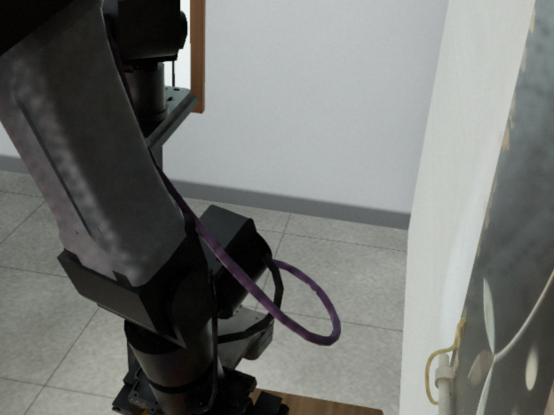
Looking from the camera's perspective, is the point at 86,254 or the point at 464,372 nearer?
the point at 86,254

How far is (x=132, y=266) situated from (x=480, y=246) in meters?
0.621

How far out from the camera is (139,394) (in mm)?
575

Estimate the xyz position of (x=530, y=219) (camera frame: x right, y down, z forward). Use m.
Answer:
(0.233, 0.011, 0.627)

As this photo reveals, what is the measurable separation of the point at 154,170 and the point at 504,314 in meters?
0.429

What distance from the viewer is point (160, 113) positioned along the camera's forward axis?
30.89 inches

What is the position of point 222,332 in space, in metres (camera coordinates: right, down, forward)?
(-0.047, 0.107, 0.596)

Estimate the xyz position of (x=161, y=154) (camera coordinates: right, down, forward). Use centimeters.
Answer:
(-14.0, -6.4, 84.2)

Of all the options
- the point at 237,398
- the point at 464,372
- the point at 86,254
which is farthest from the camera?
the point at 464,372

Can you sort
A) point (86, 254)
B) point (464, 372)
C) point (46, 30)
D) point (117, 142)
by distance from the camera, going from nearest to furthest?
point (46, 30)
point (117, 142)
point (86, 254)
point (464, 372)

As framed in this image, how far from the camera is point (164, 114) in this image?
31.17 inches

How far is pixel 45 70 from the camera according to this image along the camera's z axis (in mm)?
300

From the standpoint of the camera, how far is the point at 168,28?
2.365 ft

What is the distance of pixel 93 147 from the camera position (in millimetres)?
346

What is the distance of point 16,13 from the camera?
0.260m

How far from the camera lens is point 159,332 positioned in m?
0.434

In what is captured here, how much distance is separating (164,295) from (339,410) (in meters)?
0.366

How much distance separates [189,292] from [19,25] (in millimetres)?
218

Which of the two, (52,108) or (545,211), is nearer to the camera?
(52,108)

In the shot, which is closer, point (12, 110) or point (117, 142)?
point (12, 110)

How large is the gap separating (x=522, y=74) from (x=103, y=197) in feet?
1.908

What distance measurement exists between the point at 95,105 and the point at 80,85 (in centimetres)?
1.6

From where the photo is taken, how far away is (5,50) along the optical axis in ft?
0.856
